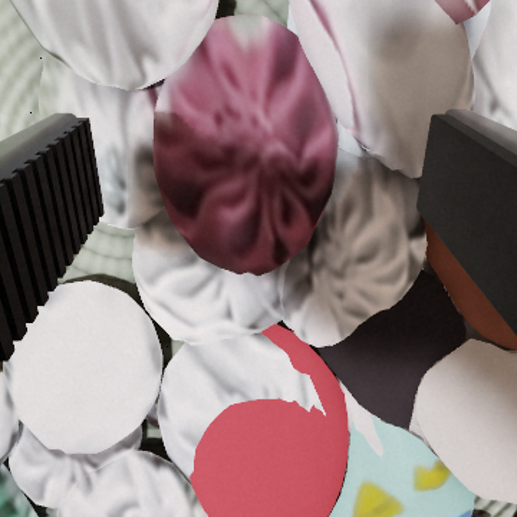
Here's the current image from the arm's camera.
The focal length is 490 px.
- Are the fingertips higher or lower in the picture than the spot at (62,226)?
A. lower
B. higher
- B.
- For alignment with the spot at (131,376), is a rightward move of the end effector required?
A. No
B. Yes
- A.
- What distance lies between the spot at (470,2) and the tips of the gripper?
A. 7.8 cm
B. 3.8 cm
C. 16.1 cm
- A.
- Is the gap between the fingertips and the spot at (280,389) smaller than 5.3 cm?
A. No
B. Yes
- A.
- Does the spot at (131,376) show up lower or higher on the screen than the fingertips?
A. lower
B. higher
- A.
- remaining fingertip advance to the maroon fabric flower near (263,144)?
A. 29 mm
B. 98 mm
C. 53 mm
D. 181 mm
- A.
